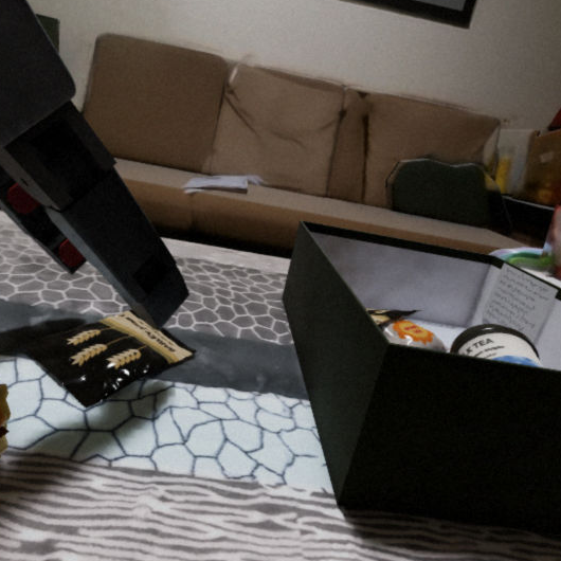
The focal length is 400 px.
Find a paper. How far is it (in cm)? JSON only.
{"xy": [229, 183], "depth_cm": 144.5}
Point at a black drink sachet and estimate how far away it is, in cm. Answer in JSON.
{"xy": [125, 345], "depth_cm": 37.0}
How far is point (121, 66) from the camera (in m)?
1.707
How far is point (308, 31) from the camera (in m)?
1.933
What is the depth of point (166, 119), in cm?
172.7
